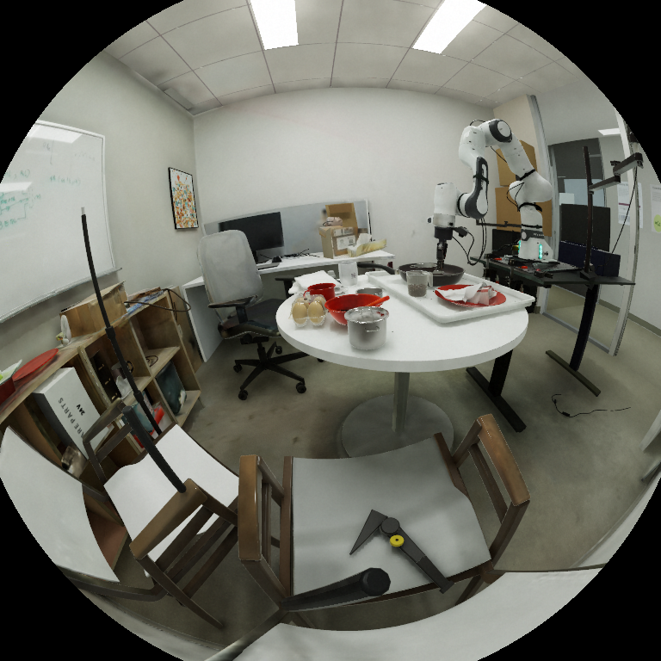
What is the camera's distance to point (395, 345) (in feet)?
1.784

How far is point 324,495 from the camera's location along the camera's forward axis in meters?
0.536

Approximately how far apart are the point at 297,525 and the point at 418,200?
2.891 meters

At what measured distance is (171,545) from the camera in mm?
288

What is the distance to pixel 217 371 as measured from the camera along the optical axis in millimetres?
1925

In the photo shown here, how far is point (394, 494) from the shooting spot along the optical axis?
0.530m

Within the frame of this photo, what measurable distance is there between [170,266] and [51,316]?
1226 mm

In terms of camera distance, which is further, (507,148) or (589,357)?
(589,357)

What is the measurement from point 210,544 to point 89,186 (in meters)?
1.720

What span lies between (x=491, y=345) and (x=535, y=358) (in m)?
1.648

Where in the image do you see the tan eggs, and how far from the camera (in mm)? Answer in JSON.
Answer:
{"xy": [304, 312], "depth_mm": 674}

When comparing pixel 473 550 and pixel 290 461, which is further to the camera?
pixel 290 461

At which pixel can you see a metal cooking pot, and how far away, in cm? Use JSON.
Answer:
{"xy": [360, 332], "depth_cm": 52.4}

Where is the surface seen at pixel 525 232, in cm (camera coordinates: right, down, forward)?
(89.4, -44.8, 83.6)

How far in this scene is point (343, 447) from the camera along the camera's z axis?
3.707 ft

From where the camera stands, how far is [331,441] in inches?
46.27

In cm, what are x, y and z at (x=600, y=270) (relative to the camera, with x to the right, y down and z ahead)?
(145.3, -32.2, 74.1)

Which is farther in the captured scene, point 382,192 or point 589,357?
point 382,192

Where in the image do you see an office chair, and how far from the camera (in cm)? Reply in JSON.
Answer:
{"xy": [226, 284], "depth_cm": 159.4}

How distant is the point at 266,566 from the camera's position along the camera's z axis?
0.908 ft
